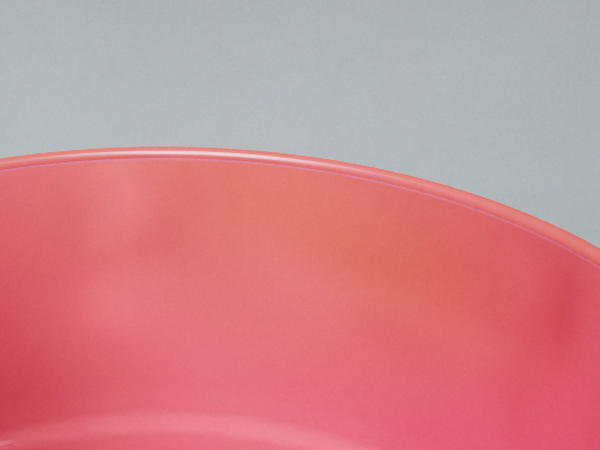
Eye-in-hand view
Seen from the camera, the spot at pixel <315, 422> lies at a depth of 12.6 centimeters.
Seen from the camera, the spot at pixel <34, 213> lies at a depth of 11.7 centimeters.
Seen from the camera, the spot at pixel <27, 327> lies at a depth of 12.1 centimeters.
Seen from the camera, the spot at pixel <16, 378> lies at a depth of 12.3 centimeters.
